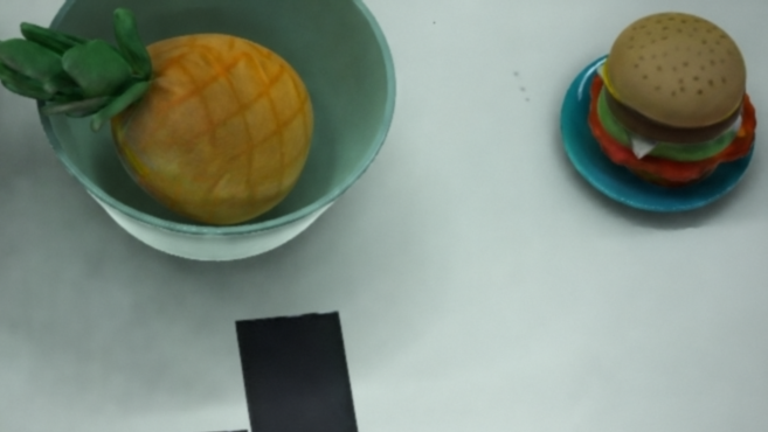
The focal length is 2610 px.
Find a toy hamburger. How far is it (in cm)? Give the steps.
Pixel: (652, 63)
Edges: (608, 70), (745, 70)
Apparent size = 745 - 608 = 137 px
True size ~ 6.6 cm
Distance from the camera = focal length * true size / apparent size = 2610 * 6.6 / 137 = 125.7 cm
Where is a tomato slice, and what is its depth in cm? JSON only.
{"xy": [613, 153], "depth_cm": 127.7}
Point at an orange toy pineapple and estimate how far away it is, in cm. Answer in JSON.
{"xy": [191, 99], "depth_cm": 119.0}
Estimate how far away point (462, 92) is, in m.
1.32
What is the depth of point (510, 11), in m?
1.35
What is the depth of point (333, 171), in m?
1.26
